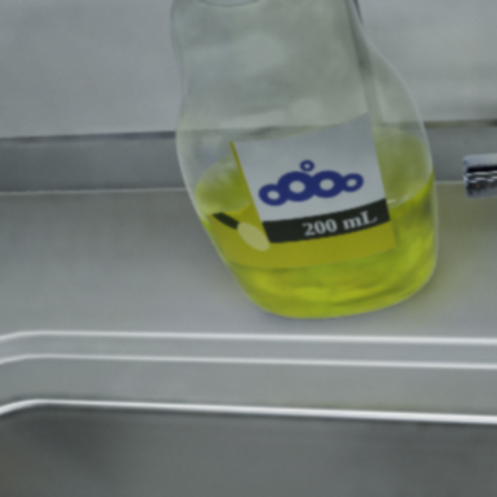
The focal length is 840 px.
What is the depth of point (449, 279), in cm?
30.1
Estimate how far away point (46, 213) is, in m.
0.36
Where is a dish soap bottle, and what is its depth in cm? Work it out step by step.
Pixel: (261, 122)
Opposite edges: (179, 163), (429, 148)
Span in the image = √((429 − 179)² + (163 − 148)²) = 250 px
Actual span ≈ 7.4 cm
Distance from the camera = focal length × actual span ÷ span in the image = 840 × 7.4 ÷ 250 = 24.9 cm
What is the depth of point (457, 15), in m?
0.31
